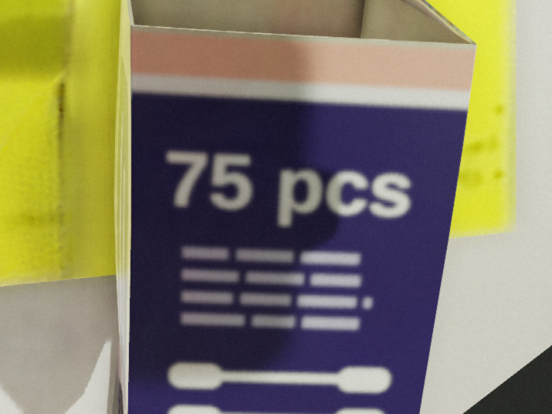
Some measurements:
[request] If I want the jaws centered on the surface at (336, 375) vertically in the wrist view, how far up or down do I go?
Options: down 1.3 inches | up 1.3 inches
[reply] down 1.3 inches
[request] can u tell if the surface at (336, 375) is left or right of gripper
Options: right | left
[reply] right
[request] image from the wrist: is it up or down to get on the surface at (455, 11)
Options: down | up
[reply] up
